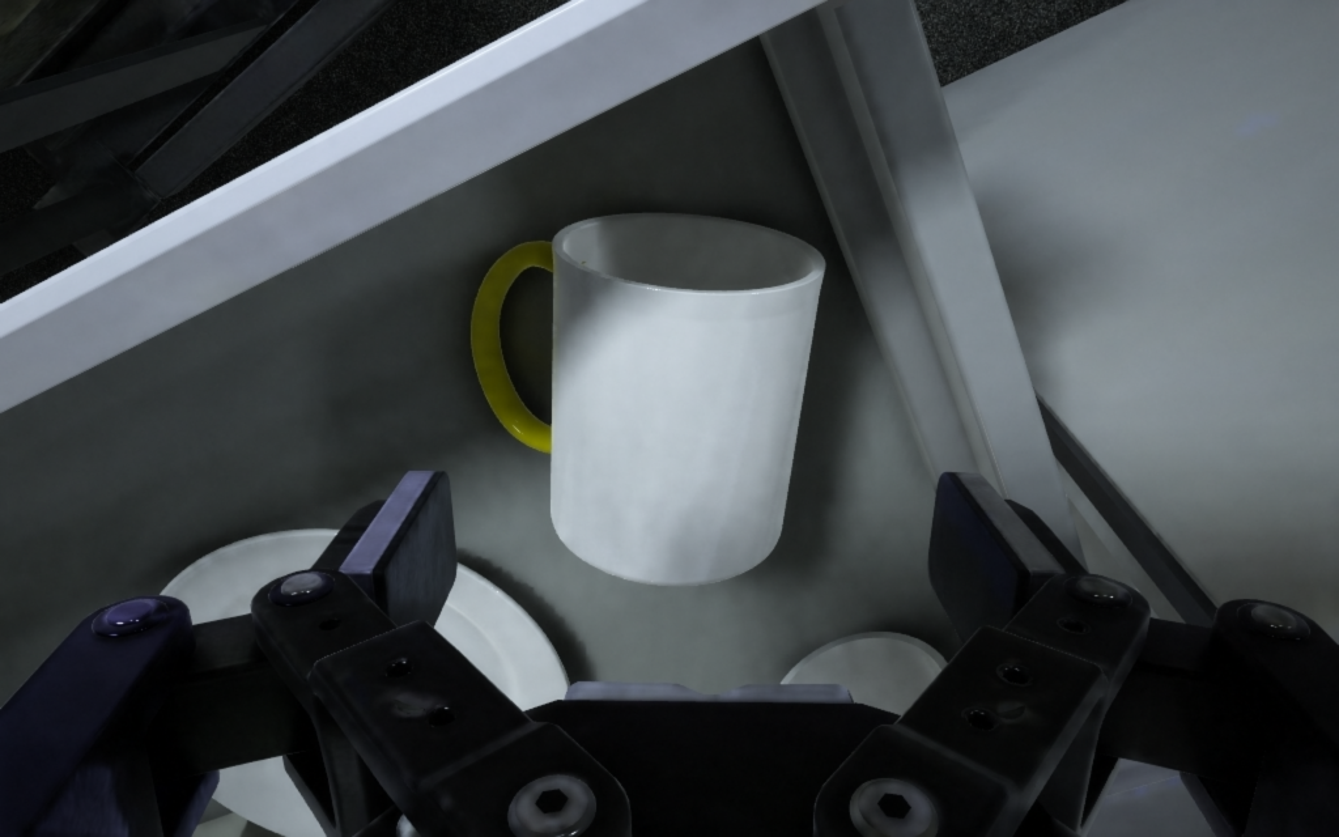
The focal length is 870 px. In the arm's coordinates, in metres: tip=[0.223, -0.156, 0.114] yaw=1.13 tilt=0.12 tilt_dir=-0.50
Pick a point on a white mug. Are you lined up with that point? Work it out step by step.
White mug: pixel (679, 394)
Going straight down, the gripper lands at: (687, 343)
Gap right in the image ≈ -0.003 m
Gap up in the image ≈ -0.016 m
Image right, in the arm's axes = (cos(yaw), sin(yaw)) = (cos(1.13), sin(1.13)) = (0.427, 0.904)
Image up, in the arm's axes = (-sin(yaw), cos(yaw)) = (-0.904, 0.427)
Move = gap right × image right + gap up × image up = -0.003 × (0.427, 0.904) + (-0.016) × (-0.904, 0.427) = (0.013, -0.010) m
New position = tip + move = (0.223, -0.156) + (0.013, -0.010) = (0.236, -0.166) m
Length of the move = √(0.013² + (-0.010)²) = 0.016 m
Lined up (within 0.02 m)? 0.016 < 0.02, so yes
